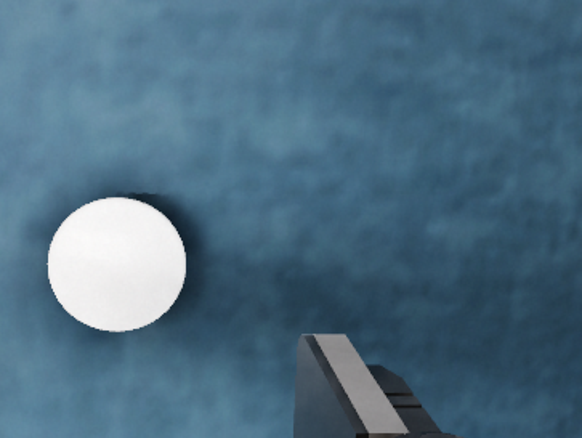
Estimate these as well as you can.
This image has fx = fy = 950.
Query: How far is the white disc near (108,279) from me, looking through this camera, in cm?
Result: 19.2
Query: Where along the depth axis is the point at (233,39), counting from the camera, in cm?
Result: 19.7
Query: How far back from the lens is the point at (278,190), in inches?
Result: 8.1
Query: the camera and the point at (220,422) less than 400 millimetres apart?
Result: Yes.
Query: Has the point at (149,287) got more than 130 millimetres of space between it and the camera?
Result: Yes.
